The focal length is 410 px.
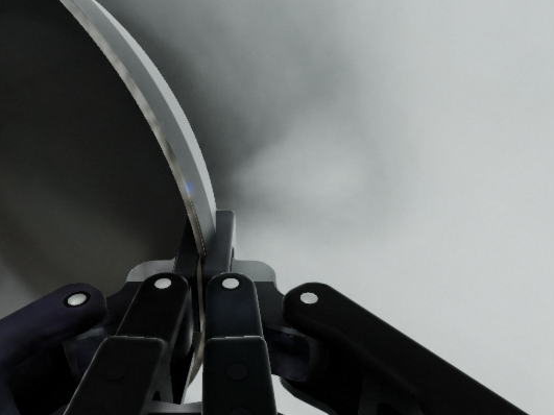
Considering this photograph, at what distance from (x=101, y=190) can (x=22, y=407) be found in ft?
0.320

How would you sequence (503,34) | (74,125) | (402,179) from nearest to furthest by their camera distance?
(503,34), (402,179), (74,125)

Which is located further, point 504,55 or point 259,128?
point 259,128

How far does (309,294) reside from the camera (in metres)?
0.095

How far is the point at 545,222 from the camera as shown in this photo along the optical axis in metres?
0.121

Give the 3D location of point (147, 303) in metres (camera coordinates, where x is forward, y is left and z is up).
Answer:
(0.091, 0.029, -0.022)

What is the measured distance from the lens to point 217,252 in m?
0.115

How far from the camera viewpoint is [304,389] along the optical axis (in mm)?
99

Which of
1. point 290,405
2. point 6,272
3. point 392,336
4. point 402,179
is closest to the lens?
point 392,336

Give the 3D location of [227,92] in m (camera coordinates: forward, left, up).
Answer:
(0.139, 0.017, 0.039)

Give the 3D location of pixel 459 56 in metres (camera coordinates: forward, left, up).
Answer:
(0.112, -0.047, 0.039)

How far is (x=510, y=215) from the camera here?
0.124 m

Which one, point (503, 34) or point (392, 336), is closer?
point (392, 336)

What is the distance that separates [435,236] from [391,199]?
0.058 ft

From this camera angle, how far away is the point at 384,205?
136 millimetres

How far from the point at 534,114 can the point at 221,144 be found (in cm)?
9.4

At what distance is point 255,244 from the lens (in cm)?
16.2

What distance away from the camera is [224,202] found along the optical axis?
0.159 meters

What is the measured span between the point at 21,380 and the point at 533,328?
14.5cm

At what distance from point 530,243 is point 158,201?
126 mm

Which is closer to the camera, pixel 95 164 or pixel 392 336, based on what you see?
pixel 392 336

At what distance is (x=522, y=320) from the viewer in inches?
5.33
